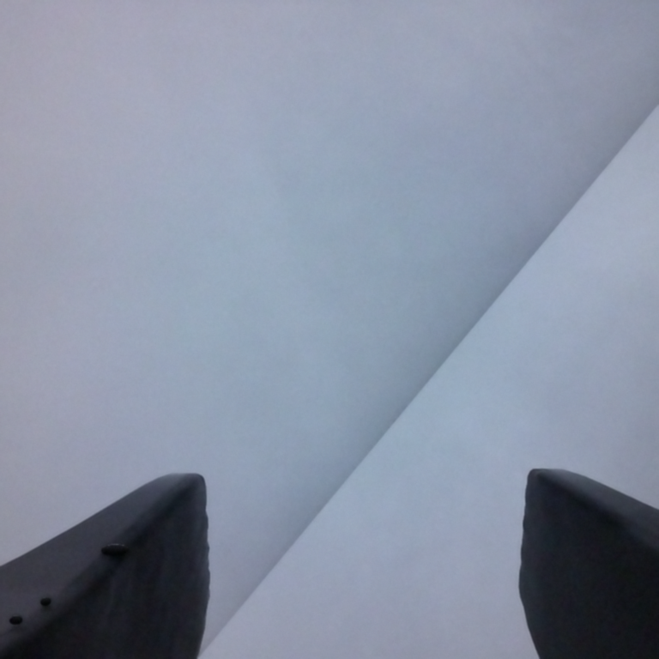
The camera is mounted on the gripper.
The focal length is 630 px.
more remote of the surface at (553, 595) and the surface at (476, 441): the surface at (476, 441)
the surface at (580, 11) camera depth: 515 mm
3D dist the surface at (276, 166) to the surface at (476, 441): 291 mm
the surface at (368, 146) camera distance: 528 mm
